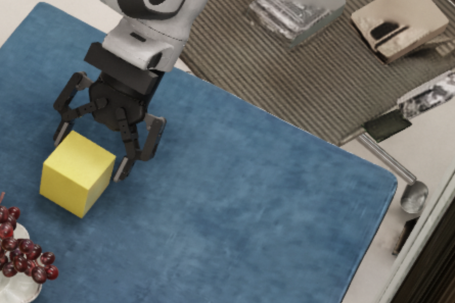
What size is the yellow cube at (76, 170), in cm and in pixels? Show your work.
Actual size ≈ 9.6 cm
Endpoints: (57, 203), (94, 142)
Size in the image = √((94 - 57)² + (203 - 142)²) = 71 px
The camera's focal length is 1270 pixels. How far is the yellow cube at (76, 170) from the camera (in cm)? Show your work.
Distance = focal length · actual size / size in the image = 1270 · 9.6 / 71 = 171.7 cm
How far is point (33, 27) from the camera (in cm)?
186.8
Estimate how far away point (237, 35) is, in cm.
228.2
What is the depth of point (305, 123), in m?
2.183
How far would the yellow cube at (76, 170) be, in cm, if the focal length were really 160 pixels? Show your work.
Distance = focal length · actual size / size in the image = 160 · 9.6 / 71 = 21.6 cm
